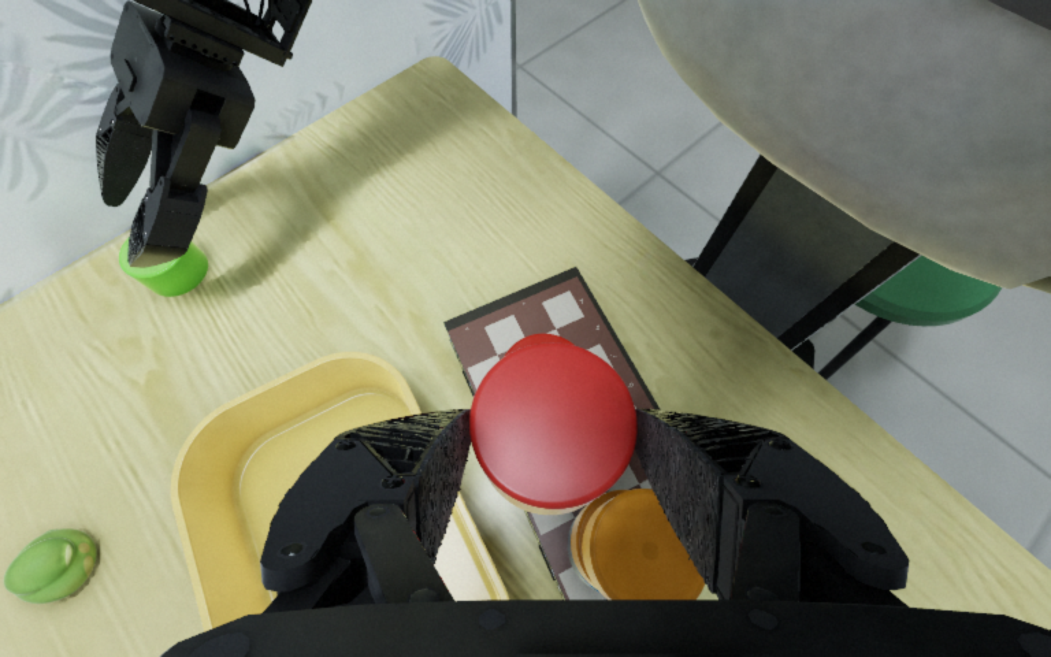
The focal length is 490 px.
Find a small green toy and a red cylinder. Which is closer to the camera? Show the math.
Small green toy: at (73, 560), depth: about 33.8 cm
Red cylinder: at (534, 403), depth: about 16.1 cm
Depths: 16.1 < 33.8
Closer: red cylinder
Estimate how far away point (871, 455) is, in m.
0.389
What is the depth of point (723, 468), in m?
0.104
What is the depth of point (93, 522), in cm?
36.6
